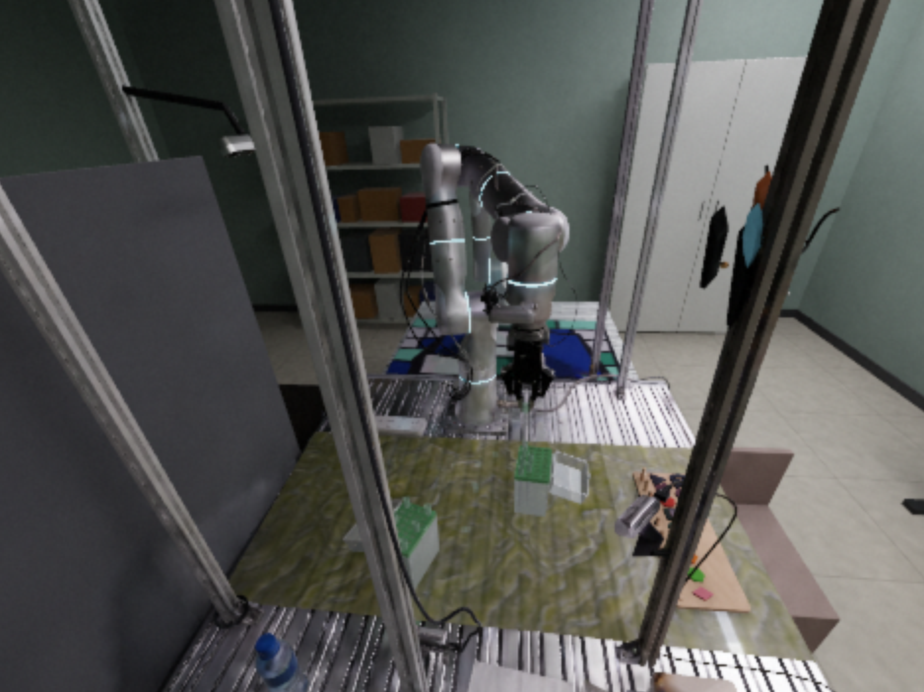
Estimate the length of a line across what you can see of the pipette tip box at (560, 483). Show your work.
True size: about 19.6 cm
Opposite edges: (514, 478), (588, 487)
Apparent size = sqrt((588 - 514)^2 + (487 - 478)^2) = 75 px
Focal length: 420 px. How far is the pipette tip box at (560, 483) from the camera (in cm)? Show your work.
Depth = focal length * true size / apparent size = 420 * 19.6 / 75 = 109.8 cm
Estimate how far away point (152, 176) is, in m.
0.75
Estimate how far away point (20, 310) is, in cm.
54.0
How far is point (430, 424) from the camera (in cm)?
143.5
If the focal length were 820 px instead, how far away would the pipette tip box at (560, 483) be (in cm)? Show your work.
Depth = focal length * true size / apparent size = 820 * 19.6 / 75 = 214.3 cm
